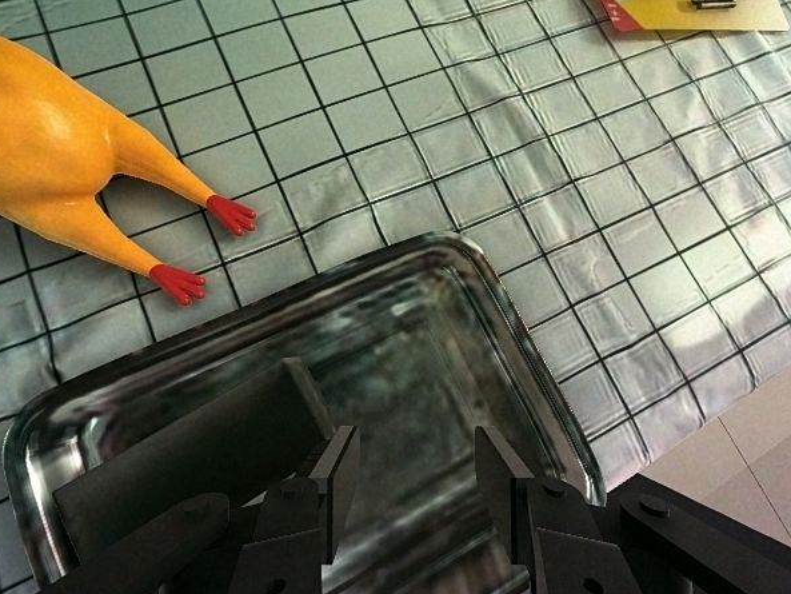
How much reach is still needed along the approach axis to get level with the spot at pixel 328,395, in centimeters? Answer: ~5.6 cm
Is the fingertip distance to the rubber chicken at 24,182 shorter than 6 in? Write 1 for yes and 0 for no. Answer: 0
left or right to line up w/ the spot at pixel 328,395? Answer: Left
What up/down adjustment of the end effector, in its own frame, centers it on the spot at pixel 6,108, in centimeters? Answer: Up 14.0 cm
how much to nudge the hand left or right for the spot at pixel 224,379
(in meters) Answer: Left 0.106 m
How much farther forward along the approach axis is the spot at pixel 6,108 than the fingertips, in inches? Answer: ~0.3 in
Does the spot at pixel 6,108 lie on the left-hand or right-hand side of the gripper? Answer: Left
